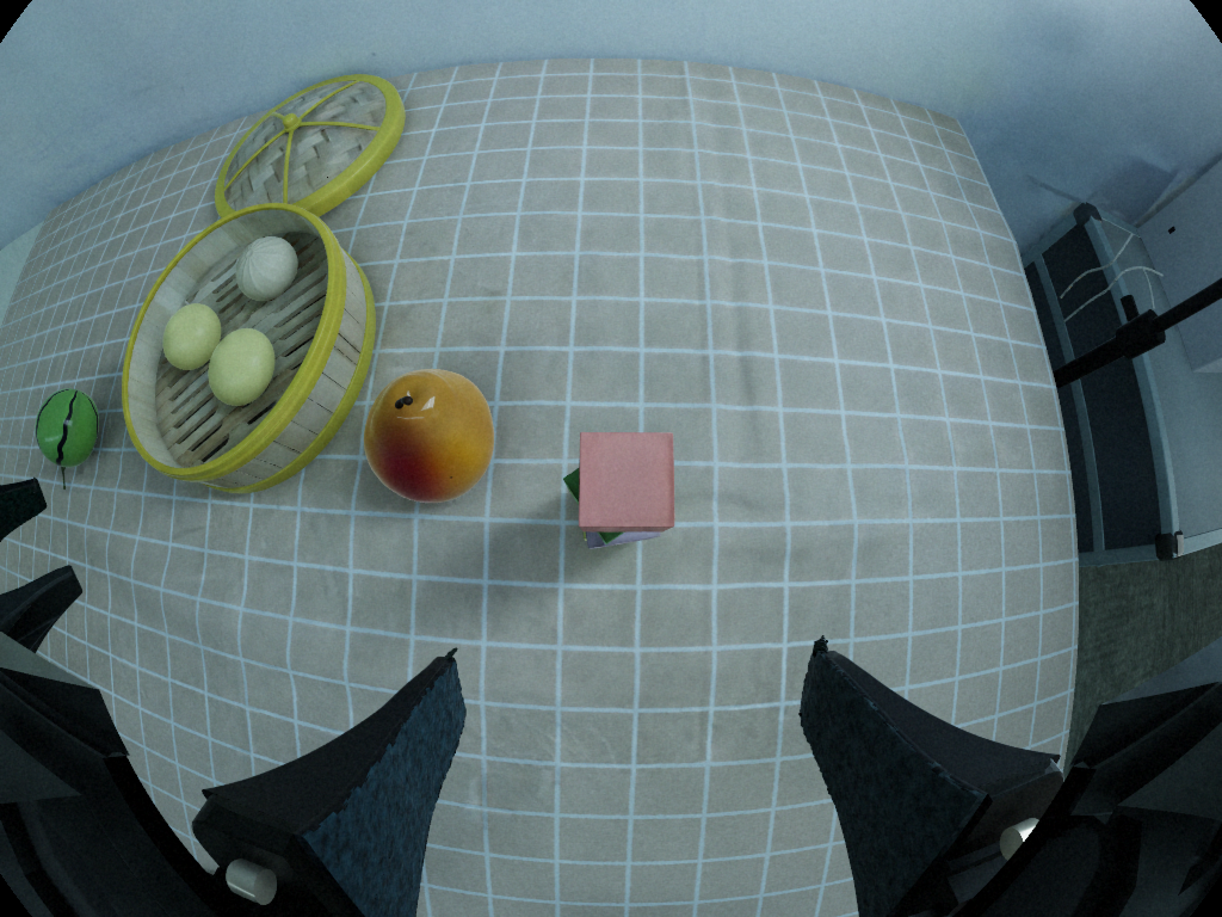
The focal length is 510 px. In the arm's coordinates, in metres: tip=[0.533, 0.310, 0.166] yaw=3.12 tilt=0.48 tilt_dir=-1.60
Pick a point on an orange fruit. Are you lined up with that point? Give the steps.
Orange fruit: pixel (431, 430)
Where the gripper would land: (620, 615)
Gap right in the picture ≈ -0.096 m
Gap up in the picture ≈ 0.096 m
Picture right, in the arm's axes = (cos(yaw), sin(yaw)) = (cos(3.12), sin(3.12)) = (-1.000, 0.022)
Picture up, in the arm's axes = (-sin(yaw), cos(yaw)) = (-0.022, -1.000)
Move = gap right × picture right + gap up × picture up = -0.096 × (-1.000, 0.022) + 0.096 × (-0.022, -1.000) = (0.094, -0.098) m
New position = tip + move = (0.533, 0.310) + (0.094, -0.098) = (0.627, 0.212) m
Distance to move = √(0.094² + (-0.098)²) = 0.136 m
Lined up (within 0.02 m)? 0.136 ≥ 0.02, so no
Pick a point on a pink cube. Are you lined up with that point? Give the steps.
Pink cube: pixel (639, 482)
Where the gripper would land: (620, 615)
Gap right in the picture ≈ 0.004 m
Gap up in the picture ≈ 0.059 m
Picture right, in the arm's axes = (cos(yaw), sin(yaw)) = (cos(3.12), sin(3.12)) = (-1.000, 0.022)
Picture up, in the arm's axes = (-sin(yaw), cos(yaw)) = (-0.022, -1.000)
Move = gap right × picture right + gap up × picture up = 0.004 × (-1.000, 0.022) + 0.059 × (-0.022, -1.000) = (-0.005, -0.059) m
New position = tip + move = (0.533, 0.310) + (-0.005, -0.059) = (0.528, 0.251) m
Distance to move = √((-0.005)² + (-0.059)²) = 0.059 m
Lined up (within 0.02 m)? 0.059 ≥ 0.02, so no
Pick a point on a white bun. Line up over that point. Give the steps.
White bun: pixel (273, 272)
Where the gripper would land: (620, 615)
Gap right in the picture ≈ -0.251 m
Gap up in the picture ≈ 0.225 m
Picture right, in the arm's axes = (cos(yaw), sin(yaw)) = (cos(3.12), sin(3.12)) = (-1.000, 0.022)
Picture up, in the arm's axes = (-sin(yaw), cos(yaw)) = (-0.022, -1.000)
Move = gap right × picture right + gap up × picture up = -0.251 × (-1.000, 0.022) + 0.225 × (-0.022, -1.000) = (0.246, -0.231) m
New position = tip + move = (0.533, 0.310) + (0.246, -0.231) = (0.779, 0.079) m
Distance to move = √(0.246² + (-0.231)²) = 0.337 m
Lined up already (within 0.02 m)? 0.337 ≥ 0.02, so no
